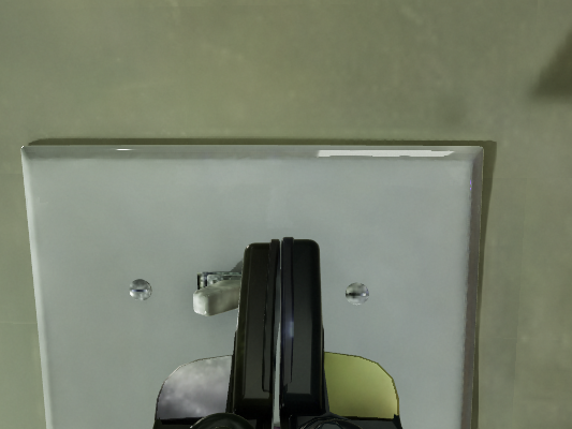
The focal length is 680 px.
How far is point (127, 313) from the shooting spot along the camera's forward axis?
19.4 centimetres

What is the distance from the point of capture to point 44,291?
195mm

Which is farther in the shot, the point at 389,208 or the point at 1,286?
the point at 1,286

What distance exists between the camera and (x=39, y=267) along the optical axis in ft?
0.64

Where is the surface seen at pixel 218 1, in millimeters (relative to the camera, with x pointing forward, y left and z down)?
(178, 18, -56)

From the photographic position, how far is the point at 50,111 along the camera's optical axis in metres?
0.19

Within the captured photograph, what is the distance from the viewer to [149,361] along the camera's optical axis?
0.646 ft

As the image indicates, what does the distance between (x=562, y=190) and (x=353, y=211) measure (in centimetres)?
5.5

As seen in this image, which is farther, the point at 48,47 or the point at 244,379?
the point at 48,47

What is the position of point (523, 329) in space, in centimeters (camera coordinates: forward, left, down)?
(18.6, -6.5, 3.2)

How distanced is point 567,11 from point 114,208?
128mm

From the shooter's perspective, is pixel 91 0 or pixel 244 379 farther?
pixel 91 0

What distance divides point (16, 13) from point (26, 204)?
0.05m

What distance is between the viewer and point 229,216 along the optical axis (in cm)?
18.5

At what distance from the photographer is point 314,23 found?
0.18 m

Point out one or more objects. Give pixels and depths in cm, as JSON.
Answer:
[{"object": "light switch toggle", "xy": [226, 300], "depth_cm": 18.2}]

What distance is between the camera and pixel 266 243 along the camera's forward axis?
134 millimetres

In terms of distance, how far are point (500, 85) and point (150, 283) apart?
0.11 meters
